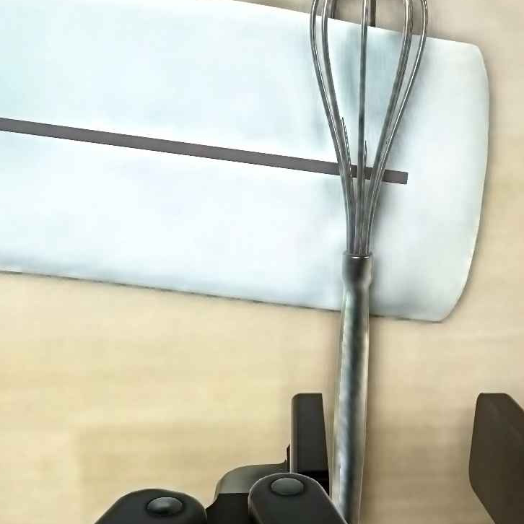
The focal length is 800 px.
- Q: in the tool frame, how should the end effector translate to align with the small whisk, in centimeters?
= 0.6 to the left; 0.3 up
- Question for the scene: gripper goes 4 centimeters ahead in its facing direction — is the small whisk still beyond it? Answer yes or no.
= No.
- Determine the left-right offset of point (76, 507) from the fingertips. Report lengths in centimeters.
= 7.6 to the left
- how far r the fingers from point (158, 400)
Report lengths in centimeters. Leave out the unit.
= 6.1
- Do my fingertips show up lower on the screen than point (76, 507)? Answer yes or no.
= No.
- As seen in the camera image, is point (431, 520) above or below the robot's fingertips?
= Below.
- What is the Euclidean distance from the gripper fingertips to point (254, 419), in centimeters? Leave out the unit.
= 4.3
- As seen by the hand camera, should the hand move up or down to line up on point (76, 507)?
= down
